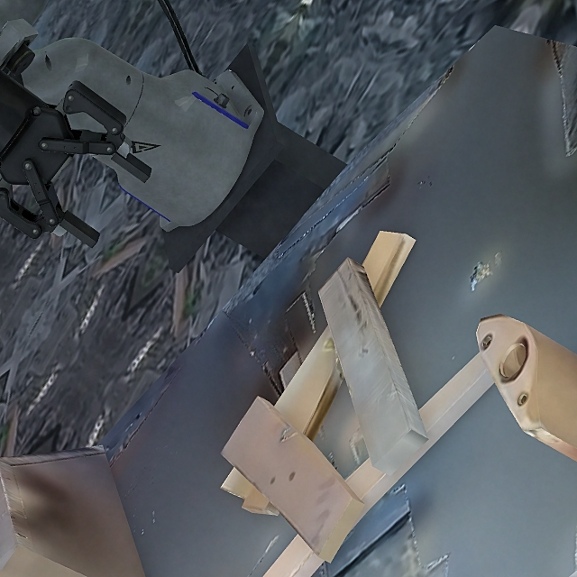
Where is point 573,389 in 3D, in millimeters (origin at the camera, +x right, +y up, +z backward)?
(213, -75, -1538)

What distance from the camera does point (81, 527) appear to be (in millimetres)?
2051

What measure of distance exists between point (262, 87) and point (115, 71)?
0.201 meters

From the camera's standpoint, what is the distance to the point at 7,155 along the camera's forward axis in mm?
1832

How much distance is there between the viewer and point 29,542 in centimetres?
195.1

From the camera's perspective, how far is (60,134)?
1823 millimetres

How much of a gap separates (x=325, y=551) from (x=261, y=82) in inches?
30.27

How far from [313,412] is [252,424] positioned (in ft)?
0.268

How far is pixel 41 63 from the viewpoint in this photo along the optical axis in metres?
2.236

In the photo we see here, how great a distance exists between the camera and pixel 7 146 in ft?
5.919

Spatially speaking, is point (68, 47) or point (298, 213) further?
point (298, 213)

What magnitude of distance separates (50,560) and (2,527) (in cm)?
6.5

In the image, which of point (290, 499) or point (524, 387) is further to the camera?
point (290, 499)

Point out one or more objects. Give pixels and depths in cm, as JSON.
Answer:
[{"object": "pinkish board", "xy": [281, 451], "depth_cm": 189.8}, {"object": "grey weathered plank", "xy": [375, 363], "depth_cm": 181.9}]

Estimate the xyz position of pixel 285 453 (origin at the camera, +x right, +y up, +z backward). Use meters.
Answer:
(-0.003, -0.152, -1.890)

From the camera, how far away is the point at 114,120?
5.948ft

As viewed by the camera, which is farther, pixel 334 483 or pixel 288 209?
pixel 288 209

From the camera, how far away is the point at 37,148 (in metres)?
1.829
